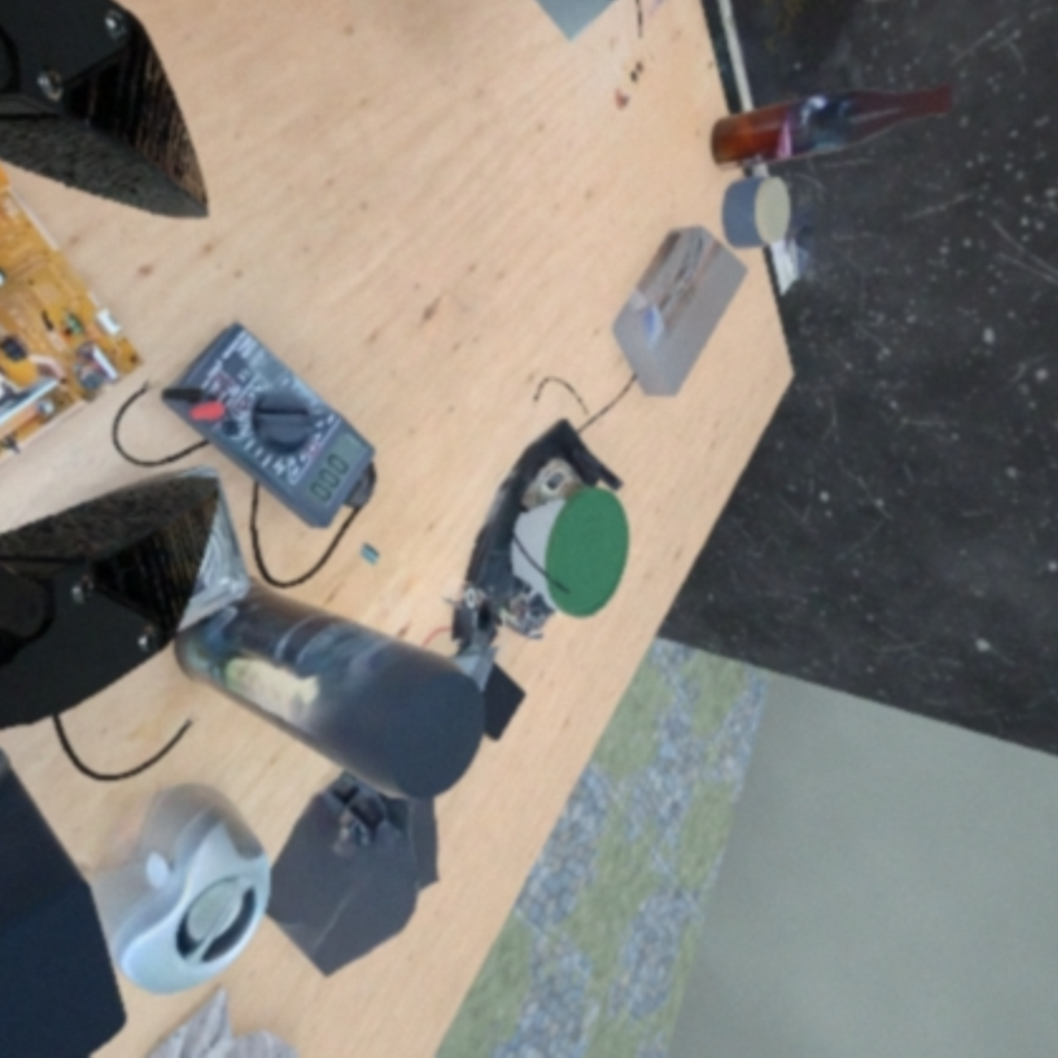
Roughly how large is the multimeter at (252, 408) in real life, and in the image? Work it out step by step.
Actual size ≈ 12.3 cm
Endpoints: (197, 358), (348, 494)
Apparent size = √((348 − 197)² + (494 − 358)²) = 203 px
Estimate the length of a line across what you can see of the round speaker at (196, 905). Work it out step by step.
Actual size ≈ 10.3 cm
Endpoints: (116, 825), (242, 951)
Apparent size = √((242 − 116)² + (951 − 825)²) = 178 px
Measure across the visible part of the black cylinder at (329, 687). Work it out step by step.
Actual size ≈ 6.5 cm
Endpoints: (298, 741), (367, 626)
Apparent size = √((367 − 298)² + (741 − 626)²) = 134 px
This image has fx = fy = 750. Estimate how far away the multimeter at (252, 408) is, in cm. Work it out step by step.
Distance = focal length × actual size ÷ apparent size = 750 × 12.3 ÷ 203 = 45.4 cm
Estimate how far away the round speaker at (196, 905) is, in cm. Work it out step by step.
Distance = focal length × actual size ÷ apparent size = 750 × 10.3 ÷ 178 = 43.4 cm
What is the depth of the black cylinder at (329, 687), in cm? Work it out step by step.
Distance = focal length × actual size ÷ apparent size = 750 × 6.5 ÷ 134 = 36.4 cm
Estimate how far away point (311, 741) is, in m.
0.37
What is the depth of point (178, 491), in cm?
17.9
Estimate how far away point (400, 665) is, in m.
0.35
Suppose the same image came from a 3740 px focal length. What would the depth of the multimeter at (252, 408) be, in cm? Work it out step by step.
Distance = focal length × actual size ÷ apparent size = 3740 × 12.3 ÷ 203 = 226.6 cm
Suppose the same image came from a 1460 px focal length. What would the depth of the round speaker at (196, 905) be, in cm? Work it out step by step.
Distance = focal length × actual size ÷ apparent size = 1460 × 10.3 ÷ 178 = 84.5 cm
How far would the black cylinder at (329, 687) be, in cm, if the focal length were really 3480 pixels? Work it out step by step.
Distance = focal length × actual size ÷ apparent size = 3480 × 6.5 ÷ 134 = 168.8 cm
